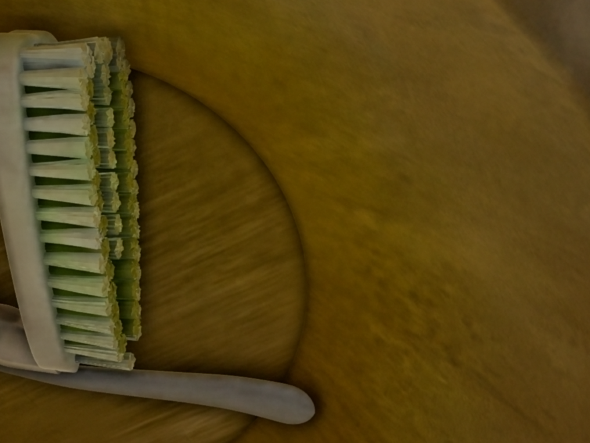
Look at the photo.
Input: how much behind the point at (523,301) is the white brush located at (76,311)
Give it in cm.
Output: The white brush located at (76,311) is 5.5 centimetres farther back.
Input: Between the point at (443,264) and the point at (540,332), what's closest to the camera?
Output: The point at (540,332) is nearer the lens.
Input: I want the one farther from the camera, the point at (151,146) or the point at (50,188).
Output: The point at (151,146).
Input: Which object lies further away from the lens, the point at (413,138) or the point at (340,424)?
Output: That's the point at (340,424).
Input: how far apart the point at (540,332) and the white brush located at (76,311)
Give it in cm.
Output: About 12.9 centimetres.
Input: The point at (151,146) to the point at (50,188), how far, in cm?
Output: The distance is about 4.6 centimetres.
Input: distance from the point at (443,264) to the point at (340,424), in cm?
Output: About 7.9 centimetres apart.
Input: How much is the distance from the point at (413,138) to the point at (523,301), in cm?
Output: The distance is about 4.3 centimetres.
